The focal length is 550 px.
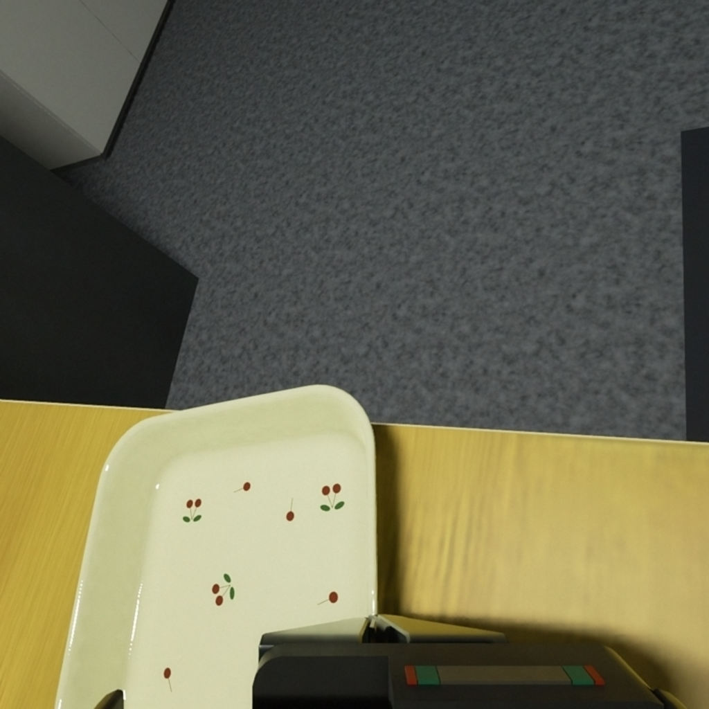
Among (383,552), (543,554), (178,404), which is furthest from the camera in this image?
(178,404)

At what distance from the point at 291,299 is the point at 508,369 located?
0.58m

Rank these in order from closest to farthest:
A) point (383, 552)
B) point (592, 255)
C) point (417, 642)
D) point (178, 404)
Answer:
point (417, 642), point (383, 552), point (592, 255), point (178, 404)

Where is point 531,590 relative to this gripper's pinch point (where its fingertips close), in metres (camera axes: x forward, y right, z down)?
(0.007, 0.054, -0.014)

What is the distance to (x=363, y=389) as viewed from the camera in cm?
115.3

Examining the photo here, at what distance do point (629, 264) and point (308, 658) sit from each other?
3.426ft

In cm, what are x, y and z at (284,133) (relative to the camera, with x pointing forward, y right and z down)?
(163.7, -20.7, -65.8)

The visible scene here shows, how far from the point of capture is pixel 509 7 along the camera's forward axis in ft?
4.58

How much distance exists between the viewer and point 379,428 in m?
0.24

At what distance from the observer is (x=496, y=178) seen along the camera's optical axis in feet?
3.96

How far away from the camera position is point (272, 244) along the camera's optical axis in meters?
1.47

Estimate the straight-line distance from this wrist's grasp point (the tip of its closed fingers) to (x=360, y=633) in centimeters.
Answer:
7.6

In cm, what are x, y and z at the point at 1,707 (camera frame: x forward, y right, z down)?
(27.8, -17.8, 17.8)

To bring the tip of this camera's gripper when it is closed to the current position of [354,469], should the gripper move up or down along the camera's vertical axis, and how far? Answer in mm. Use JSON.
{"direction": "up", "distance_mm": 46}

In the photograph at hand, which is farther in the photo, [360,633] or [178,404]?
[178,404]

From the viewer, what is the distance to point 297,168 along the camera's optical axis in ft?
5.07

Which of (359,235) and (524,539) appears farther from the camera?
(359,235)

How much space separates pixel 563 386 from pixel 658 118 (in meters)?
0.58

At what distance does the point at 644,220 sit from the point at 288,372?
0.79m

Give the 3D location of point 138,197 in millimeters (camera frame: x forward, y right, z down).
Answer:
(1888, -739, -538)

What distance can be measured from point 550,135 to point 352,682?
1276 mm

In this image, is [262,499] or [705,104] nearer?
[262,499]

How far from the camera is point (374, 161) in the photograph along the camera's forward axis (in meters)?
1.41

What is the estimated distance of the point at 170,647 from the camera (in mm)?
241

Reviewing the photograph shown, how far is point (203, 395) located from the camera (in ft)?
4.49

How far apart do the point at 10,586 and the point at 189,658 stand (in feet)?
0.47

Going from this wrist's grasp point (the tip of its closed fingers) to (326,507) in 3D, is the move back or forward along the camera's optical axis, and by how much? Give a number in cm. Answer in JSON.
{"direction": "forward", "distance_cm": 5.1}
